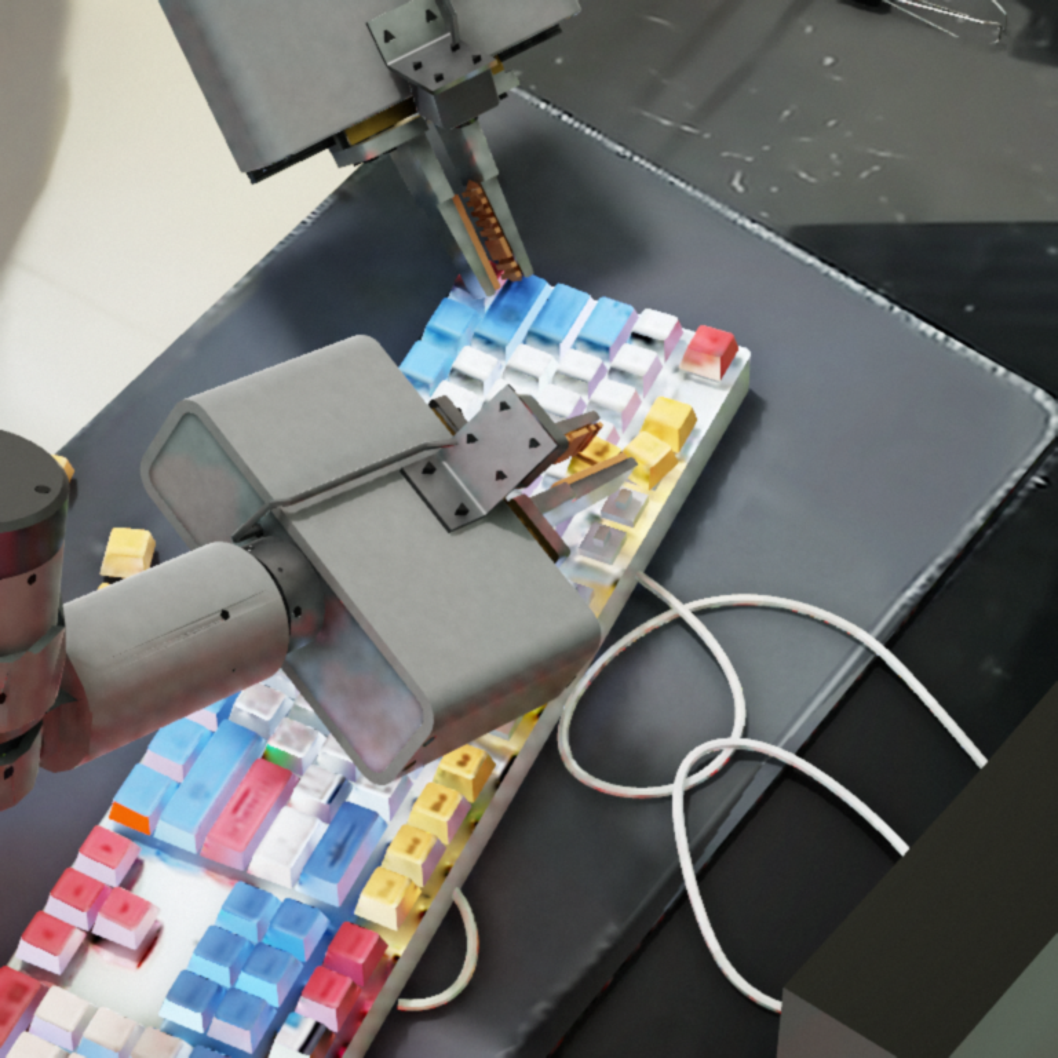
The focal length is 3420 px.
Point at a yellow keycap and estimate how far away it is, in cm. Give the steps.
Pixel: (652, 471)
Edge pixels: (629, 443), (664, 477)
Size in the image = √((664 − 629)² + (477 − 443)²) = 49 px
Actual size ≈ 1.8 cm
Distance from the camera = focal length × actual size / size in the image = 3420 × 1.8 / 49 = 125.6 cm
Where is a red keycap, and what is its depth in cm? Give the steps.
Pixel: (712, 353)
Edge pixels: (701, 374), (720, 330)
Size in the image = √((720 − 701)² + (374 − 330)²) = 48 px
Actual size ≈ 1.8 cm
Distance from the camera = focal length × actual size / size in the image = 3420 × 1.8 / 48 = 128.2 cm
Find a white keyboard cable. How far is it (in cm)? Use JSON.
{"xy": [685, 613], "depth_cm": 122.1}
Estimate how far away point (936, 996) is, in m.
0.491
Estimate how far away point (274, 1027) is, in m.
1.115
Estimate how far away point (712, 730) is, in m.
1.201
